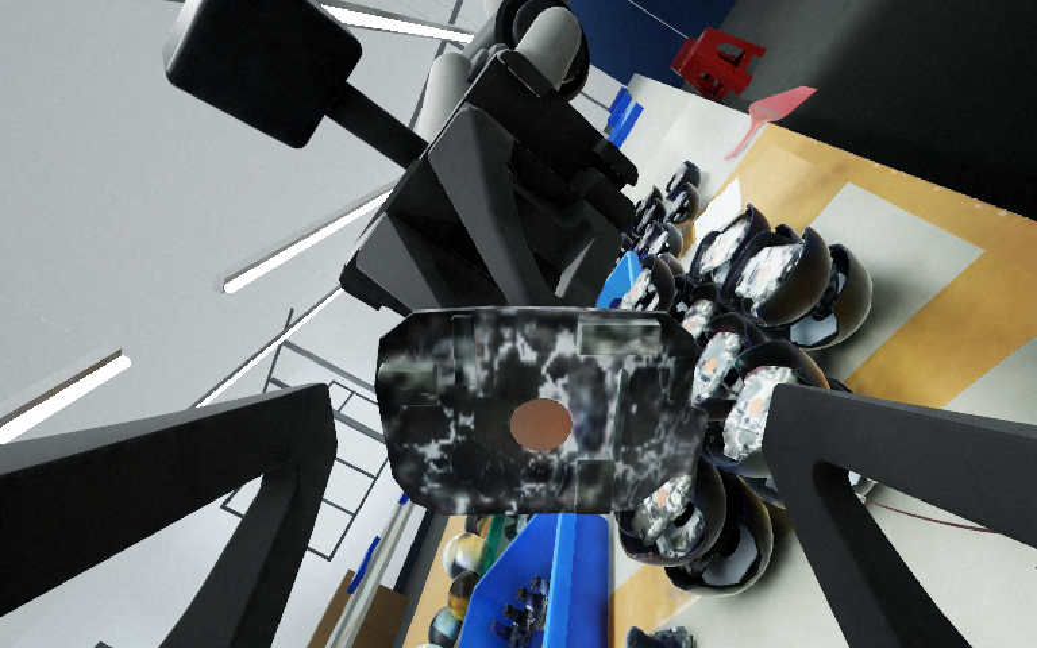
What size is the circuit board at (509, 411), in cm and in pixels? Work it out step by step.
True size ≈ 5.8 cm
Opposite edges: (379, 411), (707, 411)
Apparent size = 707 - 379 = 328 px
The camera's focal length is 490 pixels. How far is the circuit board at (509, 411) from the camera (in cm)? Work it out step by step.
Depth = focal length * true size / apparent size = 490 * 5.8 / 328 = 8.7 cm
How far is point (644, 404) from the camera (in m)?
0.09
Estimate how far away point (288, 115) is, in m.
0.16
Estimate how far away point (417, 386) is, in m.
0.08
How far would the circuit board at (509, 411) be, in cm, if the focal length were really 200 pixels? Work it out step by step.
Depth = focal length * true size / apparent size = 200 * 5.8 / 328 = 3.5 cm
